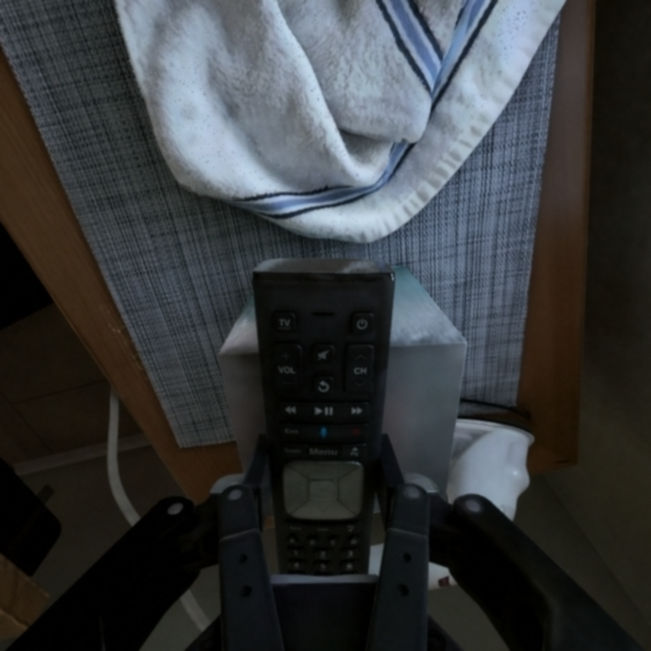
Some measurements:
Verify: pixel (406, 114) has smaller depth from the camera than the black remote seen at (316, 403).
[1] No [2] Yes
1
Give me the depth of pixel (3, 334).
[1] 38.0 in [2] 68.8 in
1
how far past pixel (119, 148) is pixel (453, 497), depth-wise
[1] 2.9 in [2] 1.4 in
2
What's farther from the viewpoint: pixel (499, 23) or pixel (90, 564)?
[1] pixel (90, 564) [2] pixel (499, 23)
1
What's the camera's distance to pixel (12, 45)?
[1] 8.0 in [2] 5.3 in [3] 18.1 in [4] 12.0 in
1
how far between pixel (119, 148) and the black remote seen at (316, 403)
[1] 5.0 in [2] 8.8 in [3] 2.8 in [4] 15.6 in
2
